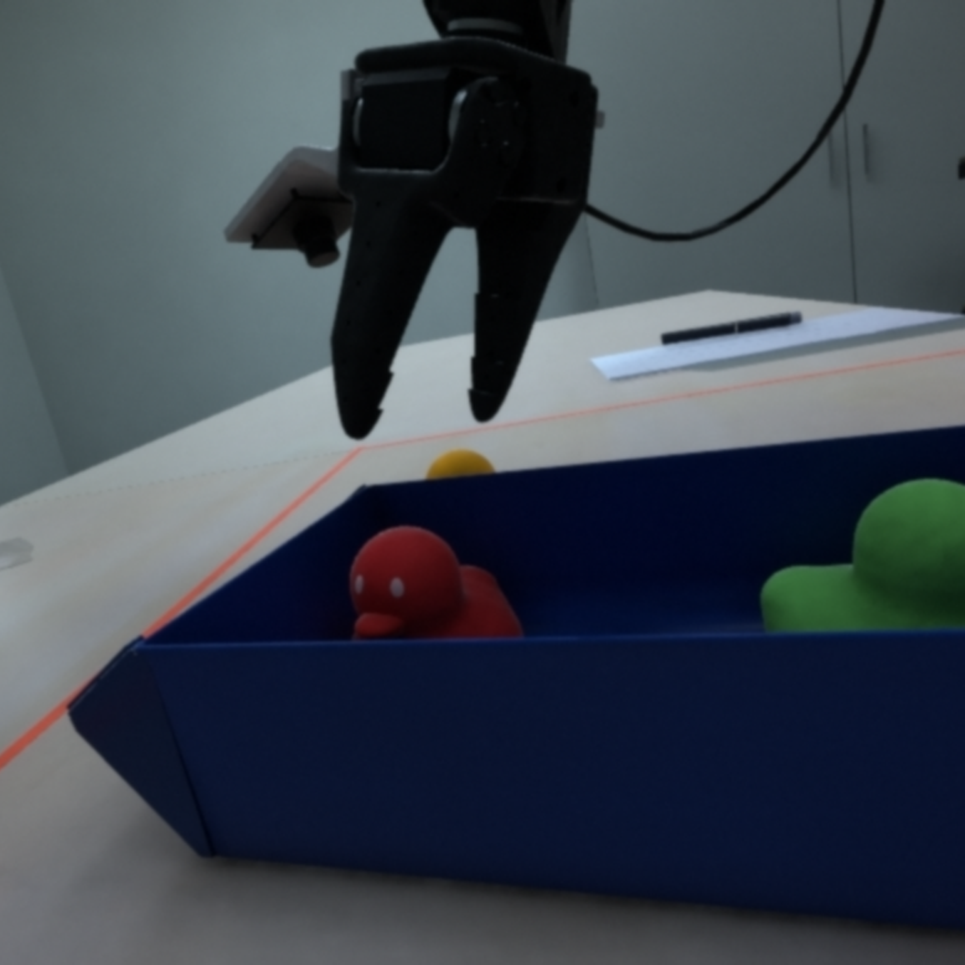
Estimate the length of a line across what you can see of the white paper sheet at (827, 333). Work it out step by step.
True size ≈ 30.0 cm
Edge pixels: (601, 372), (951, 313)
Size in the image = √((951 − 601)² + (372 − 313)²) = 355 px
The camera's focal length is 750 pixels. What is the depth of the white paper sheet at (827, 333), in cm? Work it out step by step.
Depth = focal length × true size / size in the image = 750 × 30.0 / 355 = 63.4 cm
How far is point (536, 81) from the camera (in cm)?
18.2
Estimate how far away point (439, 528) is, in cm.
21.9
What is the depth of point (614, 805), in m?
0.11
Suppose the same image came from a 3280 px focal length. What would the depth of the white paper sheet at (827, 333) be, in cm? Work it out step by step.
Depth = focal length × true size / size in the image = 3280 × 30.0 / 355 = 277.2 cm
